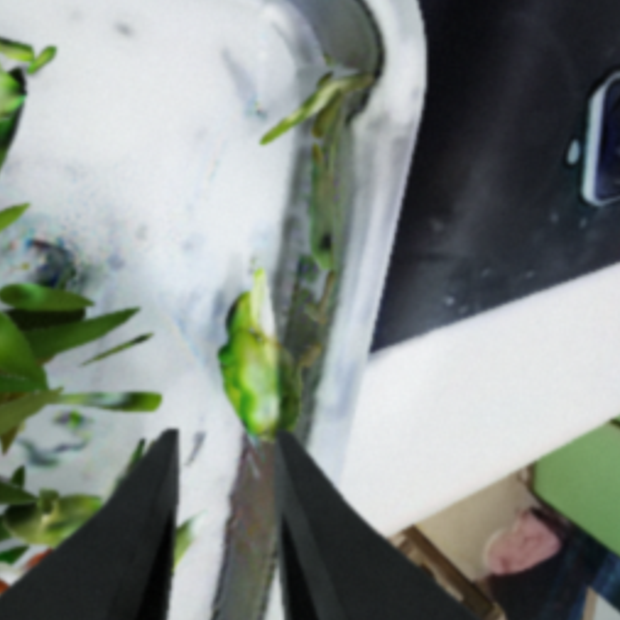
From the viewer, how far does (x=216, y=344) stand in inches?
5.76

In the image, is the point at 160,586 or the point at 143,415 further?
the point at 143,415

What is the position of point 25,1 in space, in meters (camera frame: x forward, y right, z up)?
(0.088, -0.058, 0.063)

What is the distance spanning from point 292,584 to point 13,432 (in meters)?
0.065

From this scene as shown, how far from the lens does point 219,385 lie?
15.2cm

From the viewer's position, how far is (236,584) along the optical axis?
0.179 metres

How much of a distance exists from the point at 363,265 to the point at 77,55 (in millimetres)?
84

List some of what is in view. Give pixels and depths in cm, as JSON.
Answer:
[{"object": "green chili", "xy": [256, 400], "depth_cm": 14.1}]

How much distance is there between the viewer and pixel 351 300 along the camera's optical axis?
13.5 cm

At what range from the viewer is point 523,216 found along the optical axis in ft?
0.655

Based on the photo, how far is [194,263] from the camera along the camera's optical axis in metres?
0.133

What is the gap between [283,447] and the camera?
0.102 metres

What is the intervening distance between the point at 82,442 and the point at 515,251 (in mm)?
162

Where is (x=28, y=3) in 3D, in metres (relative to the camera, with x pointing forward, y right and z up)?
(0.088, -0.058, 0.062)

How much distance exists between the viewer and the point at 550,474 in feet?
5.945

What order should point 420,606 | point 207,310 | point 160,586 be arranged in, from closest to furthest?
point 420,606, point 160,586, point 207,310

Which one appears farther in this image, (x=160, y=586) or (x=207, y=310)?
(x=207, y=310)

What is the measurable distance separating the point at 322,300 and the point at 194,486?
0.236ft
